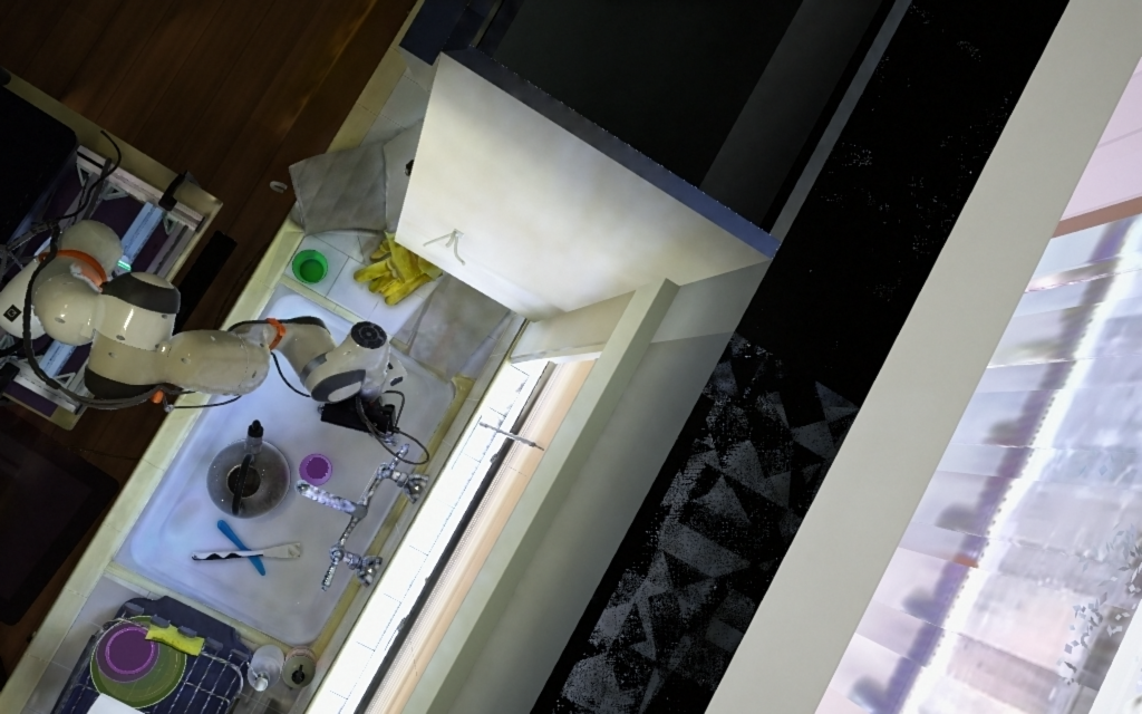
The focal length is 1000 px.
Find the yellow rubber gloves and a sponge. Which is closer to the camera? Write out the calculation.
Yellow rubber gloves: at (406, 281), depth ≈ 232.2 cm
Sponge: at (184, 645), depth ≈ 207.3 cm
Depths: 207.3 < 232.2
Answer: sponge
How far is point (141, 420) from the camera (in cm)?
309.3
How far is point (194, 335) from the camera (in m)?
1.621
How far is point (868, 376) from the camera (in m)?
0.918
